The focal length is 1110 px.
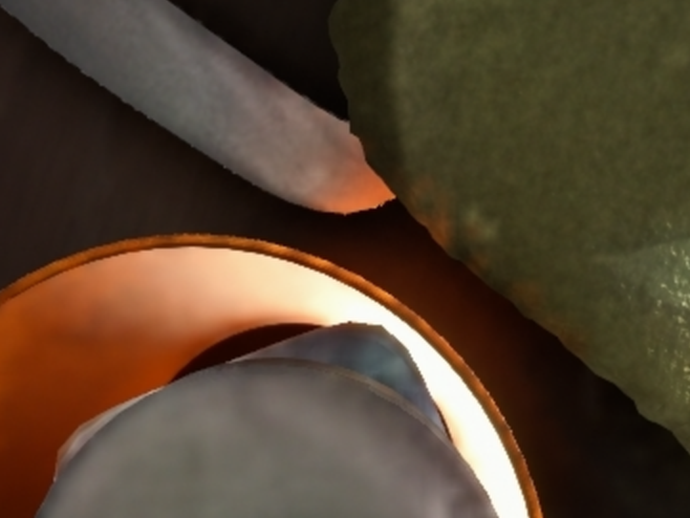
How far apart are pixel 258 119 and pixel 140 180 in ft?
0.10

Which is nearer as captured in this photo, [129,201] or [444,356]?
[444,356]

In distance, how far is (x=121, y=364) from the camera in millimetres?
172

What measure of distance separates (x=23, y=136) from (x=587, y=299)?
0.369 ft

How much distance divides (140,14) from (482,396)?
0.371 ft

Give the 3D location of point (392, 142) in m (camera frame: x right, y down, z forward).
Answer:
(0.007, -0.017, 0.158)

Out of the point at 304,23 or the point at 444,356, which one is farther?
the point at 304,23

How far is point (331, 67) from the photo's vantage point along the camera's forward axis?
0.673 feet

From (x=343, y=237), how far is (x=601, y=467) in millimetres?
62

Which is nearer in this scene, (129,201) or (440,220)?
(440,220)

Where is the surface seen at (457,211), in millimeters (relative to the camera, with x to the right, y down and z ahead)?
(16, -7, 157)

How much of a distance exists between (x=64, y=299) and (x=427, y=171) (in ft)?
0.18

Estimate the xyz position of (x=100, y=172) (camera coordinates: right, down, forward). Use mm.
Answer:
(-45, -16, 208)

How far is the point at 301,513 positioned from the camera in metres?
0.09

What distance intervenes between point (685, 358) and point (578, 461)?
0.05 metres

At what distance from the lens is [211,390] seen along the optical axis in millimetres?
91

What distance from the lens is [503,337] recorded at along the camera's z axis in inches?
7.84

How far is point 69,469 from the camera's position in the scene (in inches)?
3.58

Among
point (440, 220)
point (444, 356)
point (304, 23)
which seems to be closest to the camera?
point (444, 356)

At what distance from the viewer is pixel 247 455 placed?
0.298 feet

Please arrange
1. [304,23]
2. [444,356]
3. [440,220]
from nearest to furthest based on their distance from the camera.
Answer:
[444,356] → [440,220] → [304,23]

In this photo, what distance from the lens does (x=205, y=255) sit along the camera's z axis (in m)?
0.12

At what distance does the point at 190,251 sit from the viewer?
122 millimetres
